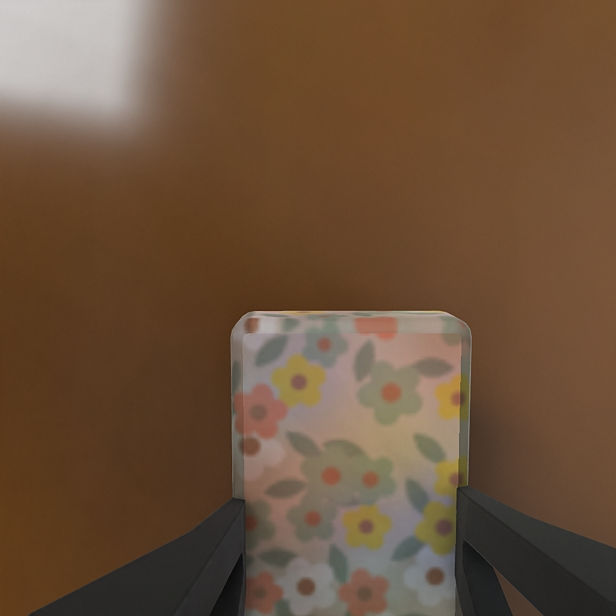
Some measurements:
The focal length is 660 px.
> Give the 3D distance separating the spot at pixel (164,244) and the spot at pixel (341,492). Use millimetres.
Around 133mm.
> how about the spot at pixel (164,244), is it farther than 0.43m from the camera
no
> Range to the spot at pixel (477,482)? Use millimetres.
That's 258mm.
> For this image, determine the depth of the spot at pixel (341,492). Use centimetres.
That's 14.7cm.
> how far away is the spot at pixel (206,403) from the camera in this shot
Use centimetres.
Roughly 25.3cm from the viewpoint.
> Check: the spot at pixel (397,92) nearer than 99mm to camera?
no
